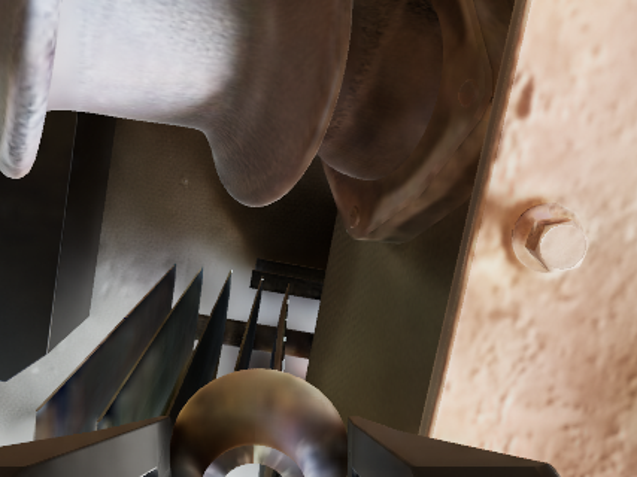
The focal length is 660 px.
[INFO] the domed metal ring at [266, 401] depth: 14.5 centimetres
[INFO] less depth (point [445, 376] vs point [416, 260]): point [445, 376]
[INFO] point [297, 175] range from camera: 26.4 centimetres
